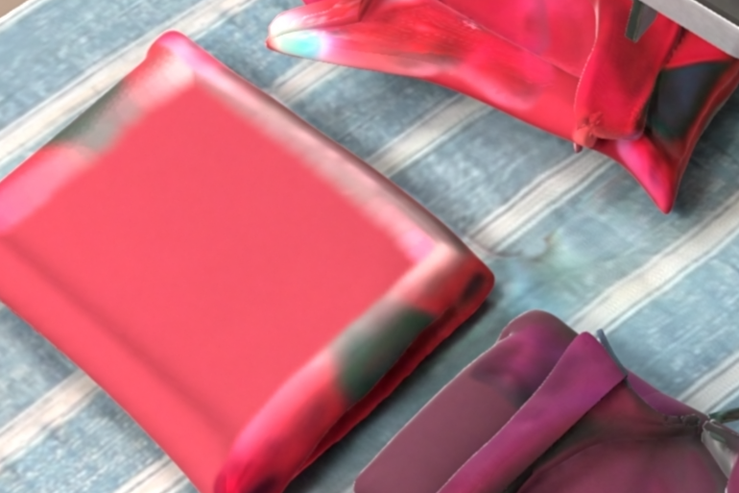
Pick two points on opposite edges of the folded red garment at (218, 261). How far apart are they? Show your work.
True size ≈ 23.5 cm
Opposite edges: (73, 119), (370, 411)
Size in pixels = √((370 - 73)² + (411 - 119)²) = 417 px
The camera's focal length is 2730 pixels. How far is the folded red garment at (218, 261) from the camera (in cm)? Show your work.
Depth = focal length · true size / size in pixels = 2730 · 23.5 / 417 = 153.8 cm
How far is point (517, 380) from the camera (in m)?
1.425
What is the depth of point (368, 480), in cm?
138.9
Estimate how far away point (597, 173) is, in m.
1.596
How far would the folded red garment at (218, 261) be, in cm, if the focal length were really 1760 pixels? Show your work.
Depth = focal length · true size / size in pixels = 1760 · 23.5 / 417 = 99.2 cm
